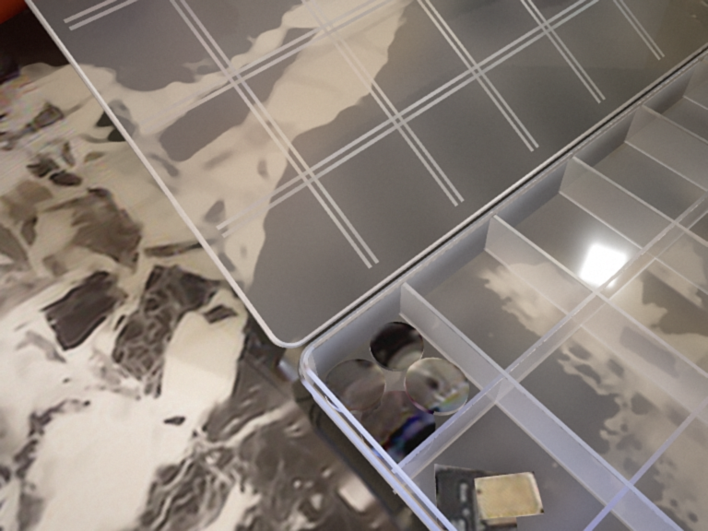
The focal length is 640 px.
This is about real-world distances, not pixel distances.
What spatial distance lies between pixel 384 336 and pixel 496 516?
0.05 m

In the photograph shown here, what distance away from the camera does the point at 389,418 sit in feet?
0.49

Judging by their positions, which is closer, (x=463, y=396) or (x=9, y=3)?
(x=463, y=396)

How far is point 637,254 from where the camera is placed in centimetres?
16.2

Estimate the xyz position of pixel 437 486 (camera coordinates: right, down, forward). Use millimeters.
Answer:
(18, 48, 141)

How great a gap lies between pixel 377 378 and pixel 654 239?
79 mm

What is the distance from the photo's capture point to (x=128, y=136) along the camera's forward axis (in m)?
0.15

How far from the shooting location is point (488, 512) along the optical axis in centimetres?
13.5

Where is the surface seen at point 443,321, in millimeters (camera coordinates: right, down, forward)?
(21, 13, 152)

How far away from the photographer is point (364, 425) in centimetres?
15.0

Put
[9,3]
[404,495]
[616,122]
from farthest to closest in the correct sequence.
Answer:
1. [9,3]
2. [616,122]
3. [404,495]

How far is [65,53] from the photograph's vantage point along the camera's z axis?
155 mm

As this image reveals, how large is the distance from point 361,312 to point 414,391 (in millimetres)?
22

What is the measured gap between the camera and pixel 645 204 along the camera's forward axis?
0.563 feet

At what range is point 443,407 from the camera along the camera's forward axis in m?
0.15

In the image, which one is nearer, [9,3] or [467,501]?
[467,501]
